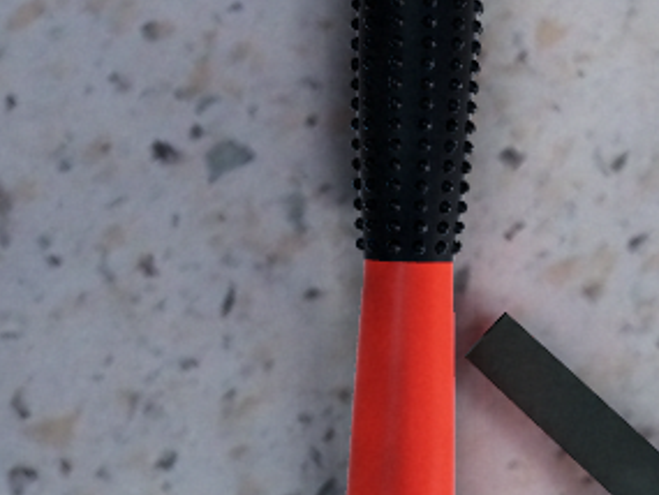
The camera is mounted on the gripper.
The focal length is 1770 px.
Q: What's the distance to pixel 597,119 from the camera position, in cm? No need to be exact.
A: roughly 20 cm
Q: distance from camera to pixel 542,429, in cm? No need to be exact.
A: roughly 20 cm
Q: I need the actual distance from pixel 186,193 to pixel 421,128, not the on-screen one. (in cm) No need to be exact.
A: roughly 3 cm
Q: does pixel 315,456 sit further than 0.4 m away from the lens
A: no
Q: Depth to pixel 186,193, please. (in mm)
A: roughly 200 mm
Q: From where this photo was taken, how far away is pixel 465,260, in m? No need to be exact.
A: roughly 0.20 m
